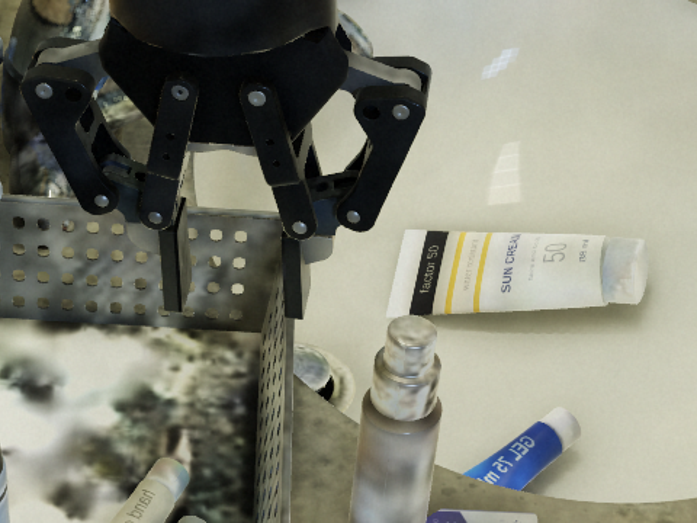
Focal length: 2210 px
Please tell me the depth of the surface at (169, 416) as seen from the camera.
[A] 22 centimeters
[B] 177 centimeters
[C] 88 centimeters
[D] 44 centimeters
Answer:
C
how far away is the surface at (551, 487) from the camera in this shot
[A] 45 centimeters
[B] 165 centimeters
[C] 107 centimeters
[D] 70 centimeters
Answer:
C
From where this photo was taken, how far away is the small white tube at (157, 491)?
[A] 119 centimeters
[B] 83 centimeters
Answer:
B
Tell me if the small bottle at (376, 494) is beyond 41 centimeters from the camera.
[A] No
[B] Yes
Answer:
B
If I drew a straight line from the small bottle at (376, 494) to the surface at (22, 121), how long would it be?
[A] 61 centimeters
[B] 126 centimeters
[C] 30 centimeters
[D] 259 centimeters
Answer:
C
